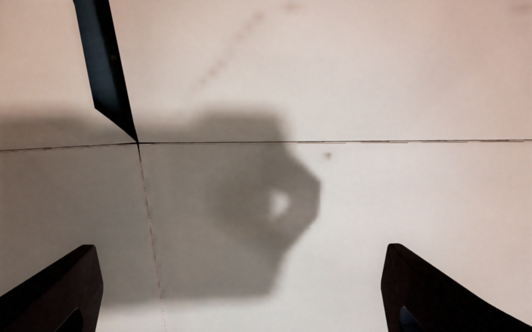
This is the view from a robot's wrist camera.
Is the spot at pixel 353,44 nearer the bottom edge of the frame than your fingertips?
No
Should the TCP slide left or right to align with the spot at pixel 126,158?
Left
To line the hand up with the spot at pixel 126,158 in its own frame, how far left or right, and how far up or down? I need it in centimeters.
Left: 3.3 cm, up: 1.2 cm
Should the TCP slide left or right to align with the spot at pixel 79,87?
Left
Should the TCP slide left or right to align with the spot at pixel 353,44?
Right
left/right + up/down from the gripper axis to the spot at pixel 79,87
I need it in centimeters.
Left: 4.1 cm, up: 3.4 cm
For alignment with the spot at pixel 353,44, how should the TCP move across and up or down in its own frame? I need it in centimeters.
Right: 2.7 cm, up: 4.5 cm
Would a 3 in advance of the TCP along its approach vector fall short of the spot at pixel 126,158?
No
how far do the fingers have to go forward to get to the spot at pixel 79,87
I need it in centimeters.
2.9 cm
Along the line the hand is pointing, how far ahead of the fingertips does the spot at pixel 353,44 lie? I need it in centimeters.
2.7 cm
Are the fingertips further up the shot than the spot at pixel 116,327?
Yes
